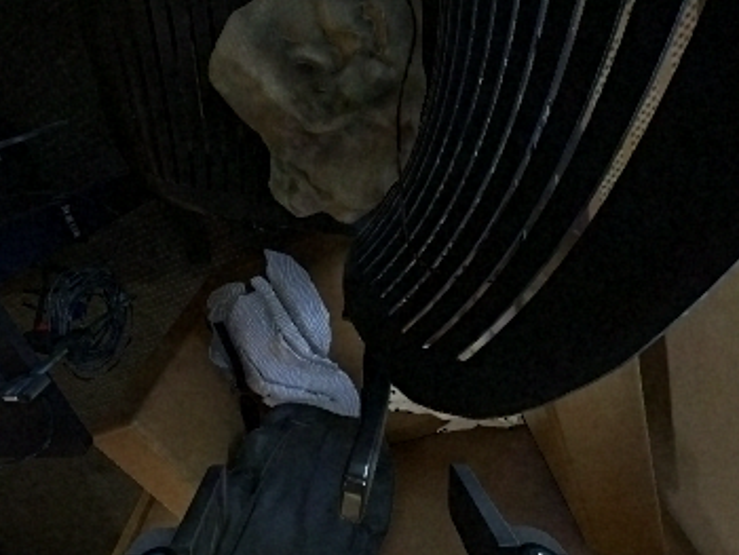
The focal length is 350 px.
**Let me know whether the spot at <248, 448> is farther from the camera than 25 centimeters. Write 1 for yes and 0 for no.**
1

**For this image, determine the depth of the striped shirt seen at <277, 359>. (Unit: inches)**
The distance between the lens and the striped shirt seen at <277, 359> is 25.7 inches.

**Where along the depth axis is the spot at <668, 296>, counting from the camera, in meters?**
Relative to the camera, the spot at <668, 296> sits at a depth of 0.168 meters.

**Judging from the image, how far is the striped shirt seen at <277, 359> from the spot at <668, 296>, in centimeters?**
In the real scene, the striped shirt seen at <277, 359> and the spot at <668, 296> are separated by 59.6 centimeters, point to point.

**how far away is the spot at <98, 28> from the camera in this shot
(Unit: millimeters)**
The spot at <98, 28> sits 405 millimeters from the camera.

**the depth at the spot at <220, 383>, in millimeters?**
The range from the camera to the spot at <220, 383> is 705 millimeters.

